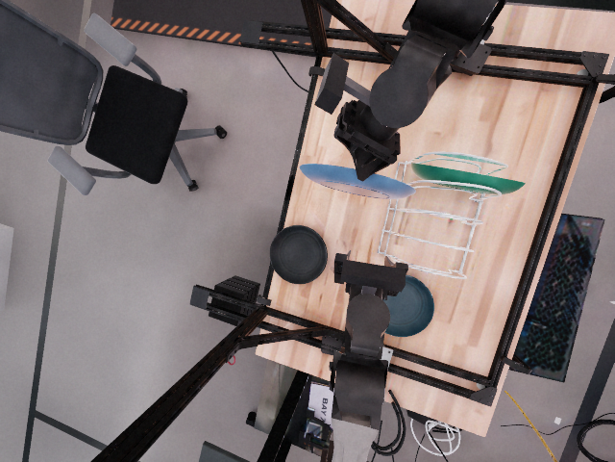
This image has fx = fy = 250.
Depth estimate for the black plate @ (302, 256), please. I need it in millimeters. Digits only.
841
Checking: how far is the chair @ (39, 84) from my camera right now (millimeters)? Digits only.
1125
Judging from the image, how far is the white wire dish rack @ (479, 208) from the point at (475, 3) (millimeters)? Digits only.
595
